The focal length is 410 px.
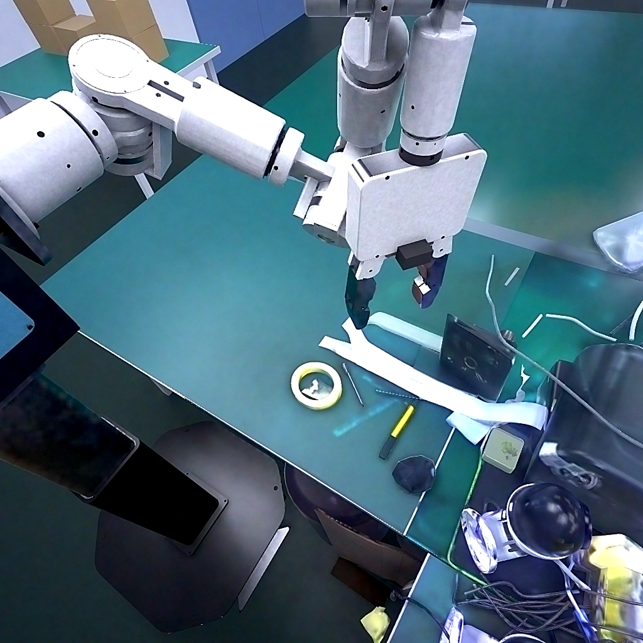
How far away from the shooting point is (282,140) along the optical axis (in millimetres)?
585

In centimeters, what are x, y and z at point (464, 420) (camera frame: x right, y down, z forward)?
(28.9, 19.9, 82.7)

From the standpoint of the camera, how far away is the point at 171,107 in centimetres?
56.1

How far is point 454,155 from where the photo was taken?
17.64 inches

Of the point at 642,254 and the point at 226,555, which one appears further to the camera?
the point at 226,555

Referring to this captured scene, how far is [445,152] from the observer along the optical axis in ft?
1.482

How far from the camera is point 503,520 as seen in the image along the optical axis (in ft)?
2.262

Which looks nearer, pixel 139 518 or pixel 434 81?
pixel 434 81

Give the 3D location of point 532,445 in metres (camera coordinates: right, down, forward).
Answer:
(0.394, 0.231, 0.766)

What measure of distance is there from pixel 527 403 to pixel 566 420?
11.1cm

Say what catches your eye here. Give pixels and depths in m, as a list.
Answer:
- brown flat carton [355,549]: 1.036 m
- black square panel [488,365]: 0.765 m
- yellow sticky tags [378,620]: 0.652 m
- white paper strip [476,420]: 0.821 m

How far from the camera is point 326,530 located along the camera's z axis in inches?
39.77

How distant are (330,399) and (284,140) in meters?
0.516

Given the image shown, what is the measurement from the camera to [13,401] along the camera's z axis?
0.583m

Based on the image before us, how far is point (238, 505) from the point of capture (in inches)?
48.97

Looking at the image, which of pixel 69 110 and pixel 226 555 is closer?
pixel 69 110

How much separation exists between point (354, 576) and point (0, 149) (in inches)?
54.89

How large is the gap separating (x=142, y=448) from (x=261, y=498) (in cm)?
52.1
